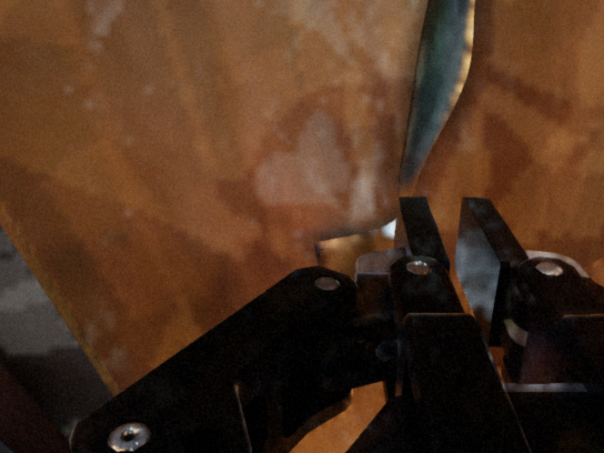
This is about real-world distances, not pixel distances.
Prompt: What's the spatial distance between the spot at pixel (558, 250) and the spot at pixel (560, 382)? Use a full sentence.
Response: Measured in 3D, the distance from the spot at pixel (558, 250) to the spot at pixel (560, 382) is 27.1cm.

Prompt: depth from camera for the spot at pixel (153, 42)
Use a full sentence.
Response: Seen from the camera, the spot at pixel (153, 42) lies at a depth of 25.2cm.

Prompt: Report the depth value at the spot at pixel (59, 366). Use a full sentence.
Response: Relative to the camera, the spot at pixel (59, 366) sits at a depth of 172.9cm.

Prompt: Which is closer: the spot at pixel (558, 250), the spot at pixel (560, 382)? Use a full sentence.
Response: Of the spot at pixel (558, 250) and the spot at pixel (560, 382), the camera is closer to the spot at pixel (560, 382).

Prompt: Given the spot at pixel (450, 214) and the spot at pixel (189, 105), return the one farther from the camera. Use a full sentence.
Response: For the spot at pixel (450, 214) versus the spot at pixel (189, 105), the deeper object is the spot at pixel (450, 214).

Prompt: Depth reading at the spot at pixel (397, 114)? Use a full sentence.
Response: The distance between the lens and the spot at pixel (397, 114) is 28.2cm.

